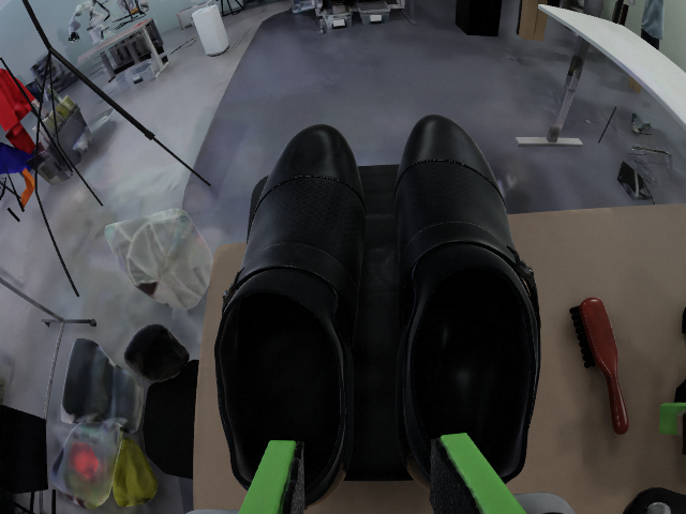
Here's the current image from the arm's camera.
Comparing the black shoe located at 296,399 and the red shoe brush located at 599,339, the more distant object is the red shoe brush.
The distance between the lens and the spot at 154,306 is 139.8 cm.
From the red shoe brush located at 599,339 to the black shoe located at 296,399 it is 29.5 cm.
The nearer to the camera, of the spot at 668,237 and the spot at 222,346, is the spot at 222,346.
